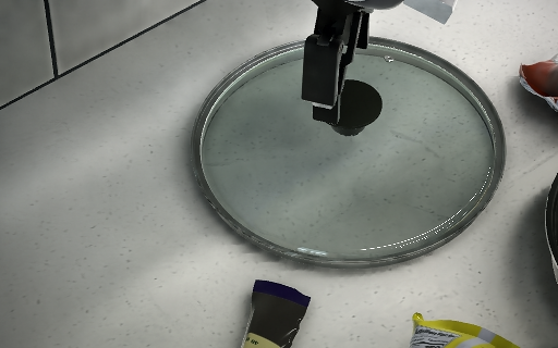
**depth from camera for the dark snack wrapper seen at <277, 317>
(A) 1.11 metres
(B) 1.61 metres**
B

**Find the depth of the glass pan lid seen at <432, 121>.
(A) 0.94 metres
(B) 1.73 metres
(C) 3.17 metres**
B

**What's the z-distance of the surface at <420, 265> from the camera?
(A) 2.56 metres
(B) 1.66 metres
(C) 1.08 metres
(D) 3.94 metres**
B

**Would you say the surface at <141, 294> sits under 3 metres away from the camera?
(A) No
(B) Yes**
B

